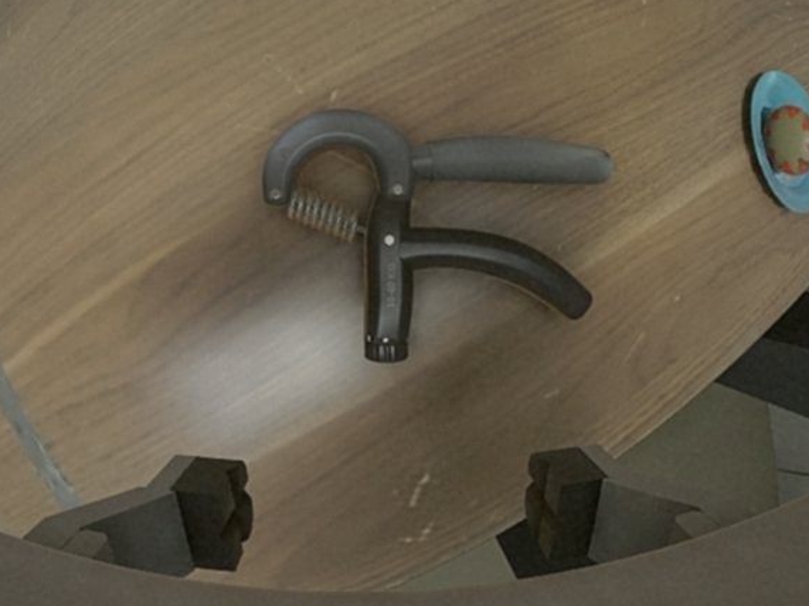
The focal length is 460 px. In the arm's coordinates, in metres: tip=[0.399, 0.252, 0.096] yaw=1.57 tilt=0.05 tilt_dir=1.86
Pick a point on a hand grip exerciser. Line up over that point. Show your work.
Hand grip exerciser: at (485, 163)
Going straight down, the gripper lands at: (368, 356)
Error right in the image ≈ 0.049 m
Error up in the image ≈ 0.085 m
Image right, in the arm's axes = (cos(yaw), sin(yaw)) = (cos(1.57), sin(1.57)) = (0.001, 1.000)
Image up, in the arm's axes = (-sin(yaw), cos(yaw)) = (-1.000, 0.001)
Move = error right · image right + error up · image up = 0.049 · (0.001, 1.000) + 0.085 · (-1.000, 0.001) = (-0.085, 0.049) m
Target = tip + move = (0.399, 0.252) + (-0.085, 0.049) = (0.314, 0.301) m
Distance to move = √((-0.085)² + 0.049²) = 0.098 m
Lined up before moving (within 0.02 m)? 0.098 ≥ 0.02, so no
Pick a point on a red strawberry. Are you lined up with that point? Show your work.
Red strawberry: at (784, 136)
Going straight down, the gripper lands at: (368, 356)
Error right in the image ≈ 0.246 m
Error up in the image ≈ 0.122 m
Image right, in the arm's axes = (cos(yaw), sin(yaw)) = (cos(1.57), sin(1.57)) = (0.001, 1.000)
Image up, in the arm's axes = (-sin(yaw), cos(yaw)) = (-1.000, 0.001)
Move = error right · image right + error up · image up = 0.246 · (0.001, 1.000) + 0.122 · (-1.000, 0.001) = (-0.122, 0.246) m
Target = tip + move = (0.399, 0.252) + (-0.122, 0.246) = (0.277, 0.498) m
Distance to move = √((-0.122)² + 0.246²) = 0.275 m
Lined up (within 0.02 m)? 0.275 ≥ 0.02, so no
